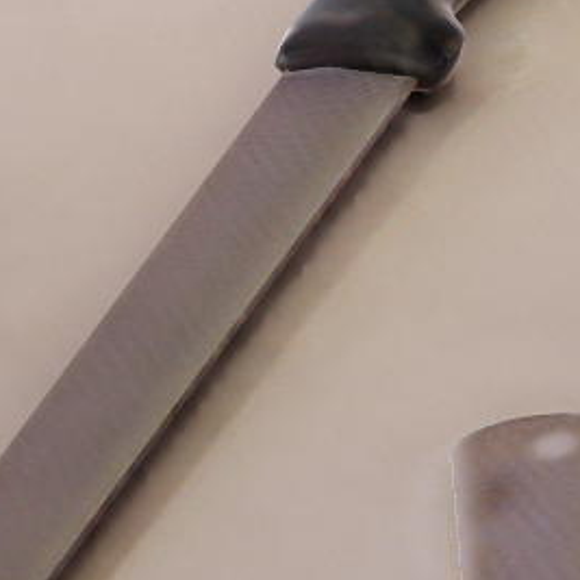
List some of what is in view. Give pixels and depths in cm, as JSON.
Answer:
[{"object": "bread knife", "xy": [35, 494], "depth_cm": 75.4}]

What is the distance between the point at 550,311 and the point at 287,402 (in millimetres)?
42

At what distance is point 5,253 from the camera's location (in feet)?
2.727

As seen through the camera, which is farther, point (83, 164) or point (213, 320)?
point (83, 164)

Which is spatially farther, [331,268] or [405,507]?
[331,268]

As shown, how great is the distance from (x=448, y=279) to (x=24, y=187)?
3.36 inches

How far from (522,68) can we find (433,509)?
0.131m

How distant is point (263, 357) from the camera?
2.585 feet

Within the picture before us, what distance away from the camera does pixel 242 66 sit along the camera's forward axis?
872 mm

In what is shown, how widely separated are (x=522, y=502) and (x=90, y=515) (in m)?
0.062

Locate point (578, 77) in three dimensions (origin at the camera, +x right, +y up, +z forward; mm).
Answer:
(46, 34, 847)

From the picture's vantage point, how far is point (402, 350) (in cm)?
78.2

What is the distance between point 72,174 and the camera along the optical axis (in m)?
0.850

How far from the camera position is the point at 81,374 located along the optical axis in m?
0.780

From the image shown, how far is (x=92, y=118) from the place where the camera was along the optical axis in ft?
2.842

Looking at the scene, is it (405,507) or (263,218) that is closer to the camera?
(405,507)

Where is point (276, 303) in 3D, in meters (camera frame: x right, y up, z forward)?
(-0.002, -0.002, 0.801)

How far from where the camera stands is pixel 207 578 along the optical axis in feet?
2.419
